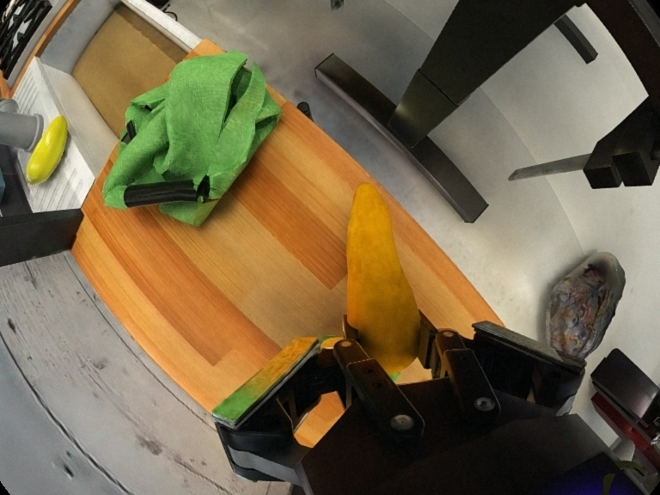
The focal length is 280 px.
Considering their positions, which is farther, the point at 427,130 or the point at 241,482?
the point at 427,130

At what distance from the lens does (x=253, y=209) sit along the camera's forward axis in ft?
0.620

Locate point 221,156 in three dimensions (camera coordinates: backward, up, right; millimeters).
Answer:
(-159, 57, -68)

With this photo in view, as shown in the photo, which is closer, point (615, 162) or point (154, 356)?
point (615, 162)

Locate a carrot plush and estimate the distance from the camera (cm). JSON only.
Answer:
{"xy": [373, 242], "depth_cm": 13.8}

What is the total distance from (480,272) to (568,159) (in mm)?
679

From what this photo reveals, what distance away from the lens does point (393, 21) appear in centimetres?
66.9

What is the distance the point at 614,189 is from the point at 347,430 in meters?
1.362

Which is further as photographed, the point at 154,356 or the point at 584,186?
the point at 584,186

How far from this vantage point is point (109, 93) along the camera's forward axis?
268 millimetres

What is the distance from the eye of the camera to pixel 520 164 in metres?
0.715

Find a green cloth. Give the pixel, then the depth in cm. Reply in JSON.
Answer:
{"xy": [184, 134], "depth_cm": 14.8}

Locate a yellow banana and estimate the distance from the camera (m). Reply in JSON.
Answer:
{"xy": [57, 131], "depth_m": 0.163}

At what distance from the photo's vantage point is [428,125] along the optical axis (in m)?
0.490

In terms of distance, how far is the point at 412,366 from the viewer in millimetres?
200

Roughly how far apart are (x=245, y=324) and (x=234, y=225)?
2.94 inches

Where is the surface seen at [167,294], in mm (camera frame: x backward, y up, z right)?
(-199, -38, -133)

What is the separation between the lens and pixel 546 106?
0.680 metres

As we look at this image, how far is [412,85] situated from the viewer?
410mm

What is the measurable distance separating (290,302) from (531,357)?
0.510 ft
